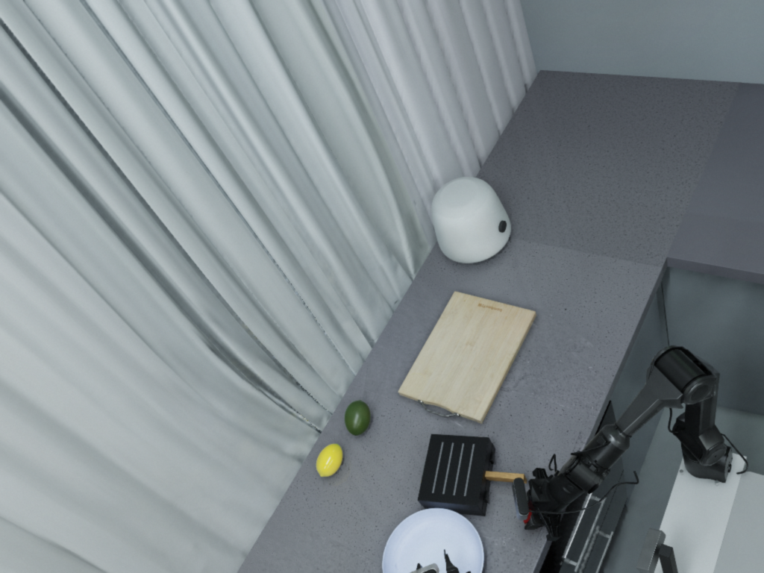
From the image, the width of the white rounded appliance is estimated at 0.19 m.
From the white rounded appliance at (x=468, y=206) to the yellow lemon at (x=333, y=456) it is 0.71 m.
